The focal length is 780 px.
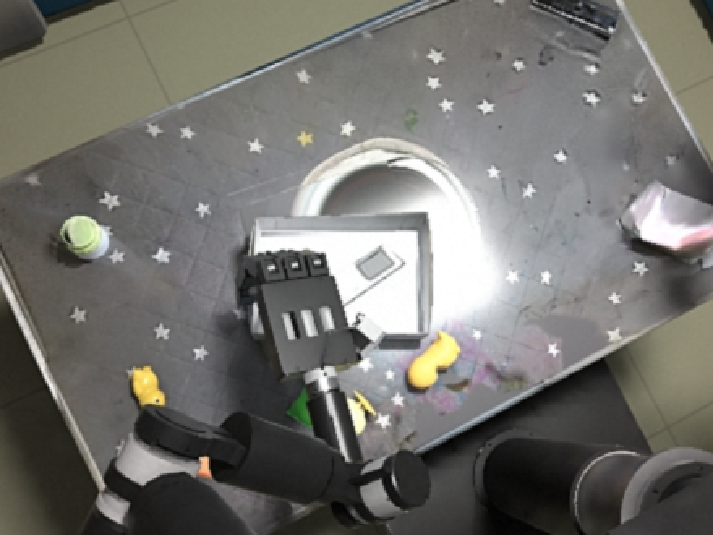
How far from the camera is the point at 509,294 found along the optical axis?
1.290 m

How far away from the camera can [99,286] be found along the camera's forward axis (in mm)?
1245

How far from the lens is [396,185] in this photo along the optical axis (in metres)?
1.312

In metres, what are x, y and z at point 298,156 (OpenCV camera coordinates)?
(-0.095, -0.184, 1.309)

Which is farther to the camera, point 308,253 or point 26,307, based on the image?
point 26,307

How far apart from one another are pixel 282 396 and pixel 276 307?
29.8cm

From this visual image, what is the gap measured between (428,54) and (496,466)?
0.767m

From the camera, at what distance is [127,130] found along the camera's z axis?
129.6cm

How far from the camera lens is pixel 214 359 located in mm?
1236

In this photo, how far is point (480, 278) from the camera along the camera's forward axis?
129.2 centimetres

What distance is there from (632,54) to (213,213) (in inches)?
31.28

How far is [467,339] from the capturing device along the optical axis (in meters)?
1.271

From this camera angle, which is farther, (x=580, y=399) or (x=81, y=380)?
(x=580, y=399)

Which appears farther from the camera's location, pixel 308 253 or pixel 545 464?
pixel 545 464

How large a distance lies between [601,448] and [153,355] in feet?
2.263

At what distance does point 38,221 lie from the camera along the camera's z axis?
1258 millimetres

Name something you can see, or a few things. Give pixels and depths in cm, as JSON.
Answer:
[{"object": "yellow duck toy", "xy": [446, 347], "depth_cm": 122.1}, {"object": "crumpled plastic bag", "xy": [681, 216], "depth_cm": 126.1}, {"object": "small yellow chick toy", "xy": [153, 396], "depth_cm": 118.4}]

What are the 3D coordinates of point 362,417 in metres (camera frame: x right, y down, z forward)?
(0.009, 0.230, 1.193)
